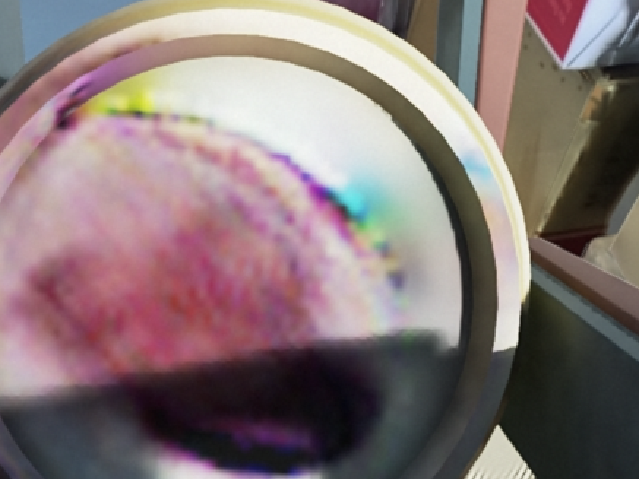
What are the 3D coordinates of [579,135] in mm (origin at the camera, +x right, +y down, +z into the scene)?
(190, -74, 647)

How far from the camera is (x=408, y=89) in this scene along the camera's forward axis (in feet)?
0.247

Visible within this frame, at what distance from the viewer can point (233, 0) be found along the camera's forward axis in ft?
0.267

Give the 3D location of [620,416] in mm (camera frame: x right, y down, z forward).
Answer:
(25, 15, 69)

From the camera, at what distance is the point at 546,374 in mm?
84

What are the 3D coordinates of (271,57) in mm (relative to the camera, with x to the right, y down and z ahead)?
(-5, -17, 77)

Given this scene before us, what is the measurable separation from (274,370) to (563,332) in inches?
1.10

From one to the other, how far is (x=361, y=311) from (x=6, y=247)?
35 mm

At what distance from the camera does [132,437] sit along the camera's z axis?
0.076 metres

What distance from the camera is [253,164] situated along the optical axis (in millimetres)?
78

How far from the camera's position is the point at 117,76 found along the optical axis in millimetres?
75

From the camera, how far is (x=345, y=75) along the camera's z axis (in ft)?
0.253

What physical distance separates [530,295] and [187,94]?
42 mm

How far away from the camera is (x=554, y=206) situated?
0.702 m

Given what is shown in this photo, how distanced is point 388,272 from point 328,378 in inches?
0.47

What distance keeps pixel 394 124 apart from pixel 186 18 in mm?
22

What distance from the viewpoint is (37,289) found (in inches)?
2.93
